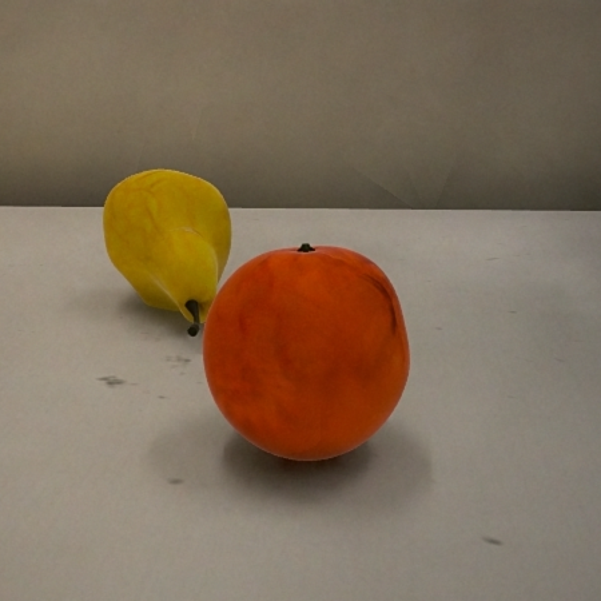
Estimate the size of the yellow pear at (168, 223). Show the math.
Physical size ≈ 6.9 cm
Edges: (143, 300), (185, 173)
Size in the image = √((185 - 143)² + (300 - 173)²) = 134 px
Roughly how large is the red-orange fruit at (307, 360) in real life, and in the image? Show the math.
Physical size ≈ 6.6 cm
Edges: (282, 248), (329, 458)
Size in the image = √((329 - 282)² + (458 - 248)²) = 215 px
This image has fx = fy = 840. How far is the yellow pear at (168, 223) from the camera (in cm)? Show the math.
Distance from the camera = focal length · physical size / size in the image = 840 · 6.9 / 134 = 43.3 cm
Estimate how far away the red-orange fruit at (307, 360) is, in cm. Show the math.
Distance from the camera = focal length · physical size / size in the image = 840 · 6.6 / 215 = 25.8 cm
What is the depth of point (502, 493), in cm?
24.9
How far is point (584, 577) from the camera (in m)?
0.21
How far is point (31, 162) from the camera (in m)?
0.77
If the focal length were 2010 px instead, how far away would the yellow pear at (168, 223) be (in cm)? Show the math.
Distance from the camera = focal length · physical size / size in the image = 2010 · 6.9 / 134 = 103.5 cm
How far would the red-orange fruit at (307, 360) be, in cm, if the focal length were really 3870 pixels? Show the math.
Distance from the camera = focal length · physical size / size in the image = 3870 · 6.6 / 215 = 118.8 cm
